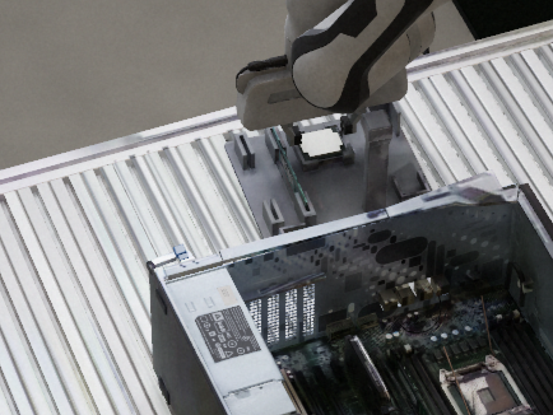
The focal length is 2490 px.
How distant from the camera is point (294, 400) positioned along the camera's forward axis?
263.7cm

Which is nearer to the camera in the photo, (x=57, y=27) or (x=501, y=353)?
(x=501, y=353)

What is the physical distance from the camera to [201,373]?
249.4 centimetres

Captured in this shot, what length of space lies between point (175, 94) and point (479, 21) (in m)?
0.556

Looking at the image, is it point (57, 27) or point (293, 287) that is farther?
point (57, 27)

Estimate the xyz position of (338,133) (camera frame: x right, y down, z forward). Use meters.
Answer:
(0.074, -0.089, 2.972)

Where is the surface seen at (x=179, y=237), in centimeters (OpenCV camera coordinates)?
(-11.2, 3.4, 286.8)

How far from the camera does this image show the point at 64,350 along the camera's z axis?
8.997ft

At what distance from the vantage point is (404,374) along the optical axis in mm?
2641

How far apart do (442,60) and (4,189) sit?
57.6cm

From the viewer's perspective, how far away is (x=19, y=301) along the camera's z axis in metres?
2.795

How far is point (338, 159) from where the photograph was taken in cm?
294.7

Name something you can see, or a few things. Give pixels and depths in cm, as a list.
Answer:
- memory module (287, 168): 291.0 cm
- silver processor chip (333, 145): 295.1 cm

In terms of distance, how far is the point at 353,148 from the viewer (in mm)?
2968

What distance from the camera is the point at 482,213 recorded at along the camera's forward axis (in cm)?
269.1

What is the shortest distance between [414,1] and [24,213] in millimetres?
594

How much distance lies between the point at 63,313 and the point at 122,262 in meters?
0.104

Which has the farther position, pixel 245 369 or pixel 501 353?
pixel 501 353
